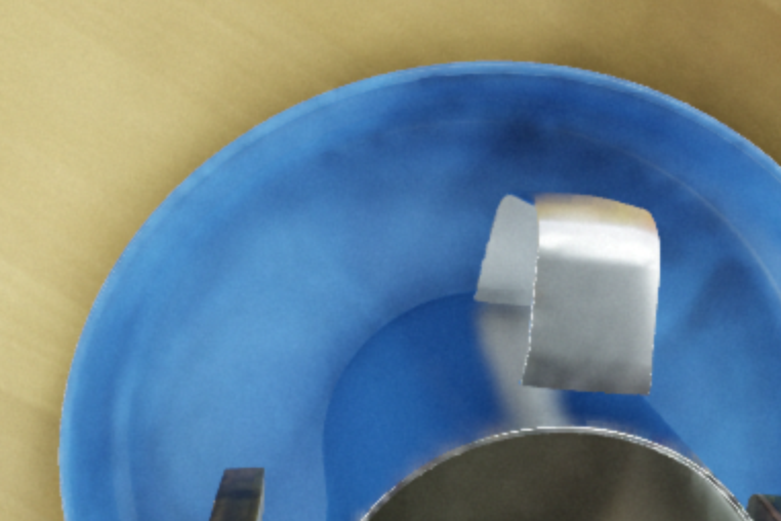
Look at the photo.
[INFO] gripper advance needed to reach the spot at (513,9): 42 mm
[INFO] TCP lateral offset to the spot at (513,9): 6 mm right
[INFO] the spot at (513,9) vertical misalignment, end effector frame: 91 mm up
